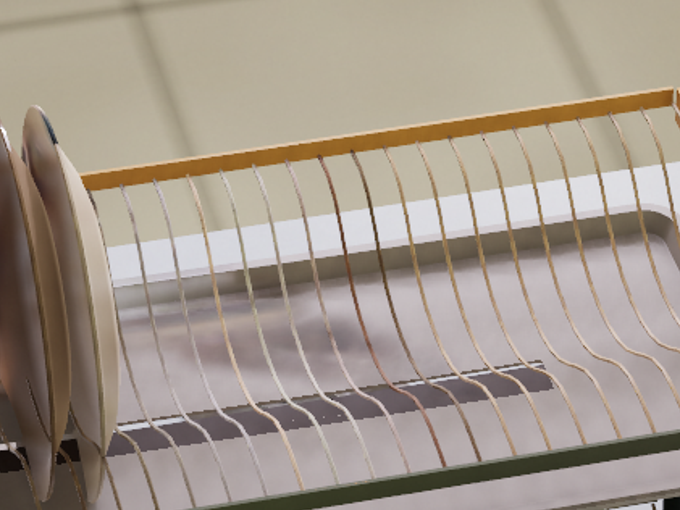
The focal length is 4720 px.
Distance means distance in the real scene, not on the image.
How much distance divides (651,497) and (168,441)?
0.803 ft

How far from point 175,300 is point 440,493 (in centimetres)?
20.4

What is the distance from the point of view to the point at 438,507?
232.9 cm

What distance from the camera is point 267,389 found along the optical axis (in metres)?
2.401

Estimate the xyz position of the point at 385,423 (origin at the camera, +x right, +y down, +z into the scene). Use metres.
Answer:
(0.023, 0.085, 2.380)

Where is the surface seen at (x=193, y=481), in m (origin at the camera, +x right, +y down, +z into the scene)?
(-0.073, 0.113, 2.345)

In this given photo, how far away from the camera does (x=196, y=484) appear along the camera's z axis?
2343mm

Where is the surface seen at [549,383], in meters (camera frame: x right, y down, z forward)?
(0.107, 0.066, 2.405)

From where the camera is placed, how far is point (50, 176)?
236.1 cm

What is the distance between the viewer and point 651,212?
2.501 m

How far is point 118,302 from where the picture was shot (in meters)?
2.452

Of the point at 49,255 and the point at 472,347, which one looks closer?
the point at 49,255

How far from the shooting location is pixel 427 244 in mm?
2481

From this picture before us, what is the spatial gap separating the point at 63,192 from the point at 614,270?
1.019 feet

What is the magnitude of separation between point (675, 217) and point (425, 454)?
0.664 feet

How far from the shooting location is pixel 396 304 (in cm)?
245.7

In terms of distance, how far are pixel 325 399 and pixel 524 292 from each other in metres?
0.143

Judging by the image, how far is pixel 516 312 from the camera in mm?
2451

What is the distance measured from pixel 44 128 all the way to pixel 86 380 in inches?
5.73
